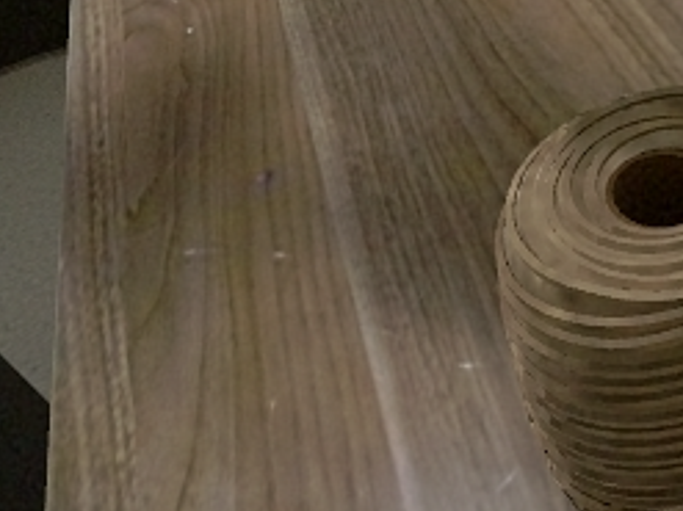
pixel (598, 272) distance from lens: 172 millimeters
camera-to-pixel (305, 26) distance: 446 millimeters
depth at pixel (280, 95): 417 millimeters
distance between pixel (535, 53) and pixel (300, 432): 174 millimeters
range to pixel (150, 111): 442 millimeters
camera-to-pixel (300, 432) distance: 300 millimeters
